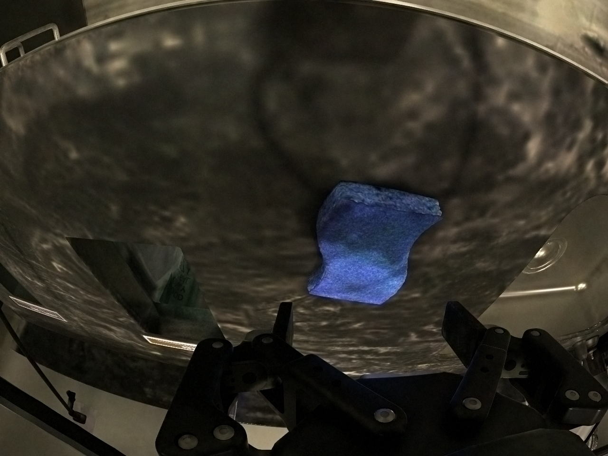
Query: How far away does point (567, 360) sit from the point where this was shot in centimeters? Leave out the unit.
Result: 7.2
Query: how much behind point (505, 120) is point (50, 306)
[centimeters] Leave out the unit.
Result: 26.4
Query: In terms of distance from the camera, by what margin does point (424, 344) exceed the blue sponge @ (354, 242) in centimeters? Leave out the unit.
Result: 19.1
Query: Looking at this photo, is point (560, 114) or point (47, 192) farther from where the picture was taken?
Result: point (47, 192)
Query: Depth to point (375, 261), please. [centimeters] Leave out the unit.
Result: 20.0
